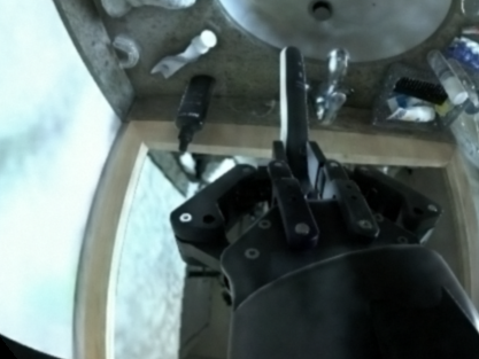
**Question:** Please give the three-axis offset from the jaws to the storage container at (394, 77). (in centimetres)
**Answer:** right by 22 cm, up by 5 cm and forward by 21 cm

**Question:** The faucet at (332, 75): how far in front of the fingers, along the direction the hand points, in centimetres?
**Answer:** 18 cm

**Question:** Distance and direction, both horizontal and vertical, from the gripper's aim to the small clear bottle at (448, 73), in centimetres?
**Answer:** right by 30 cm and up by 8 cm

**Question:** Gripper-frame vertical error to the faucet at (332, 75), in centimetres?
**Answer:** up by 5 cm

**Question:** What forward advance puts the fingertips level with the small clear bottle at (448, 73), in centimetres?
**Answer:** 15 cm

